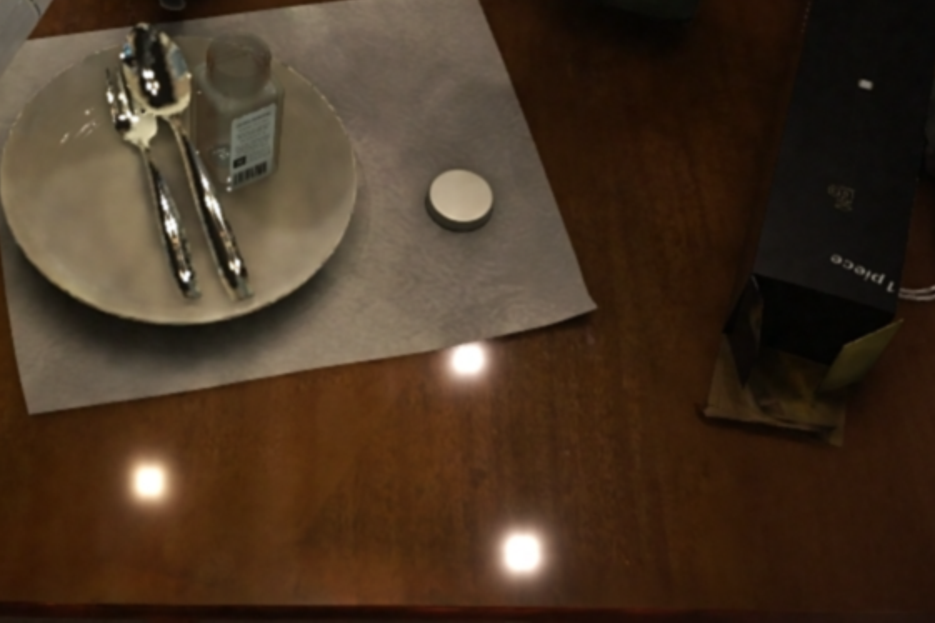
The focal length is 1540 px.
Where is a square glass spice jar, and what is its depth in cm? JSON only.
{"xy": [220, 119], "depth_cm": 90.5}
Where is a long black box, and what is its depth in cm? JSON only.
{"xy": [825, 244], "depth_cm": 90.5}
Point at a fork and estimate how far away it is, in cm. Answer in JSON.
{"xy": [172, 235], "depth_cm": 94.2}
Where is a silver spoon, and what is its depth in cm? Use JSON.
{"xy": [167, 75], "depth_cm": 100.7}
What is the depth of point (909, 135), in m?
0.95
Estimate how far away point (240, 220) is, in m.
0.96
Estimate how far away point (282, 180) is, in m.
0.98
